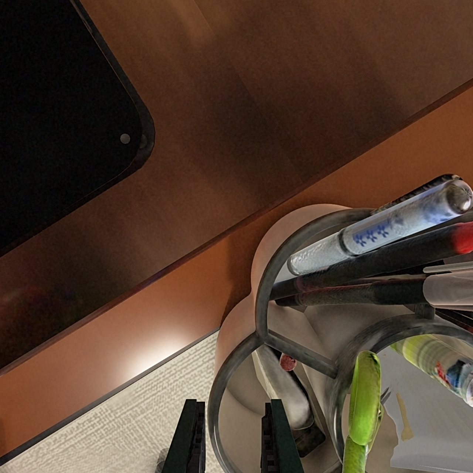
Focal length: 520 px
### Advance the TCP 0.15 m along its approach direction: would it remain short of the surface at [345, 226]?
No

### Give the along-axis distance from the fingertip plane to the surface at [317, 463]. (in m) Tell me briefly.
Roughly 0.023 m.

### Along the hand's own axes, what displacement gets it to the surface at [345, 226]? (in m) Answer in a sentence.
Go 0.058 m right, 0.066 m up and 0.088 m forward.

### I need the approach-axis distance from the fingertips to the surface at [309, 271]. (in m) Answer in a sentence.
That'd be 0.040 m.

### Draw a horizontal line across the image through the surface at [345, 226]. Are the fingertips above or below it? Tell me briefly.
In the image, the fingertips are below the surface at [345, 226].

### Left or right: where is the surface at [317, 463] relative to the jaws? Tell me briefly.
Confirmed: right.

